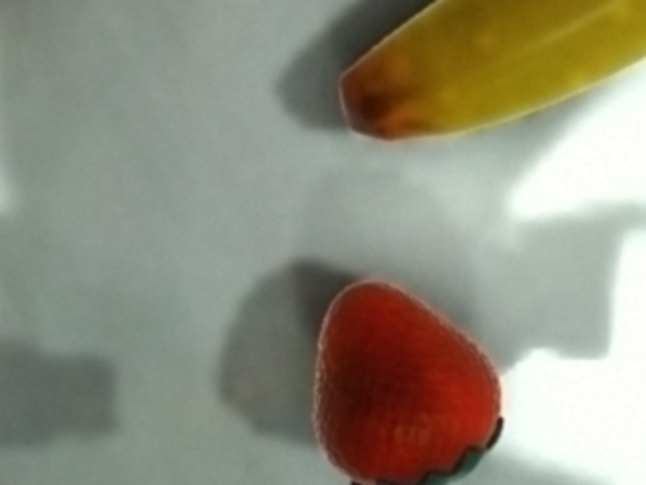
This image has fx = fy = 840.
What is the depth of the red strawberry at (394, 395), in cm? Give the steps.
Actual span ≈ 4.6 cm
Edge pixels: (323, 324), (470, 471)
Apparent span = √((470 - 323)² + (471 - 324)²) = 208 px
Distance = focal length × actual span / apparent span = 840 × 4.6 / 208 = 18.6 cm
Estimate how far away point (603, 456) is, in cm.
22.8
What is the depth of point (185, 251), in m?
0.21
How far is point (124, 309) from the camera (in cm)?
21.6
